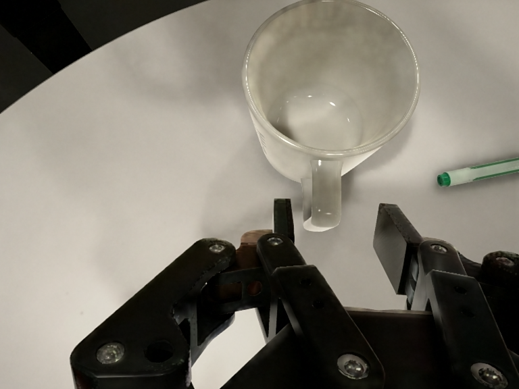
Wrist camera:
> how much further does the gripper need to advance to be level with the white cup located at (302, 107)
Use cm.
13.4 cm
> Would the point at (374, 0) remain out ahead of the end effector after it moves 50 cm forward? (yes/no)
no
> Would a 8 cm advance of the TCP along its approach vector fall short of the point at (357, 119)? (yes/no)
yes
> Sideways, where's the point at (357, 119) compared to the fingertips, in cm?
right: 3.5 cm
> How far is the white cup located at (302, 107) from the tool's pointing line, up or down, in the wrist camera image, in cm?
up: 2.8 cm
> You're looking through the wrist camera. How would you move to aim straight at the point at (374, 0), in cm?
right: 5.7 cm; up: 10.4 cm
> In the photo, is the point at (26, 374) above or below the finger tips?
below
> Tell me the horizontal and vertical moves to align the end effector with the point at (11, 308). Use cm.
left: 20.1 cm; down: 9.5 cm
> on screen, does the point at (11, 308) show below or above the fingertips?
below
